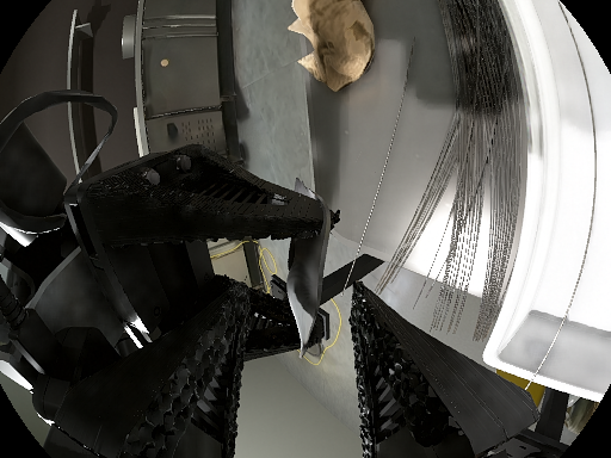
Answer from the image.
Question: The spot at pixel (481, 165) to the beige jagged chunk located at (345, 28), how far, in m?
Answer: roughly 0.201m

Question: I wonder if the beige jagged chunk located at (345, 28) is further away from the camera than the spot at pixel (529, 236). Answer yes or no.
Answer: Yes

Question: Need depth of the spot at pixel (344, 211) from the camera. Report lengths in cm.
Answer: Estimated at 33.8cm.

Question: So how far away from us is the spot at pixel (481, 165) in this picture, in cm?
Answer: Looks like 16.6cm.

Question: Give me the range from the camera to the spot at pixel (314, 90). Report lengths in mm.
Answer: It's 301mm away.

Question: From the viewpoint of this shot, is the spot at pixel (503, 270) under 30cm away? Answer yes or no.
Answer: Yes

